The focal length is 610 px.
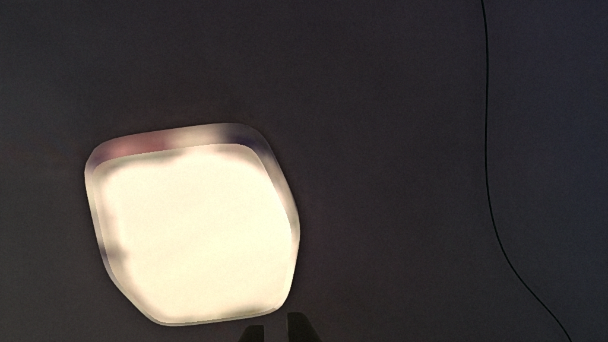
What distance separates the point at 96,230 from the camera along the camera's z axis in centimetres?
12.9

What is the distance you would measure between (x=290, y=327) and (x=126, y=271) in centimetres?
4.8

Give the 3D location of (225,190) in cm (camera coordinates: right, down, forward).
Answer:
(-1.6, 0.4, 12.6)

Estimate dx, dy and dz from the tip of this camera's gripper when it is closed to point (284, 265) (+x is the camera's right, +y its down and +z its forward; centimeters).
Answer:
(0.1, -1.2, 2.1)

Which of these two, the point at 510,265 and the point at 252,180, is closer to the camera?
the point at 252,180

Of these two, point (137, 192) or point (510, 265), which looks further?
point (510, 265)

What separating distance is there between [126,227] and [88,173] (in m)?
0.014

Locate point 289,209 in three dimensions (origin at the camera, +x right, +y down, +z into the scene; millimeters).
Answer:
(-3, 8, 130)

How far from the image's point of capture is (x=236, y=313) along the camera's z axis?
14.1 centimetres

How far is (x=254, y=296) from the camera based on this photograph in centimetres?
14.0

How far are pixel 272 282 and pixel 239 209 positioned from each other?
0.067ft

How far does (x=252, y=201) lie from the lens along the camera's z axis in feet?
0.420

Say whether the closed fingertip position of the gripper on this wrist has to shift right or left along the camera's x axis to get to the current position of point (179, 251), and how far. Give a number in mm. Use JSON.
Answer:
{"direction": "left", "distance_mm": 22}

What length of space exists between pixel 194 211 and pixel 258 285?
24mm

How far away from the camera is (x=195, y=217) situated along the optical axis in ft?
0.423

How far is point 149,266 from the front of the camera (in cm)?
13.4

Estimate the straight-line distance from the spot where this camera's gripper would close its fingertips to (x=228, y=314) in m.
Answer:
0.028

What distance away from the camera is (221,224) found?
13.0 centimetres

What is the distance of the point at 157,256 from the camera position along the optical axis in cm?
13.3

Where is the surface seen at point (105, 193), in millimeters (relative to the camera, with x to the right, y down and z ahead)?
(-40, 5, 125)

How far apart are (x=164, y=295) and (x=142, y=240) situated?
1.5 cm

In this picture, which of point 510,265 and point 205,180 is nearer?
point 205,180

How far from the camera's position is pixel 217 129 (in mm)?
123
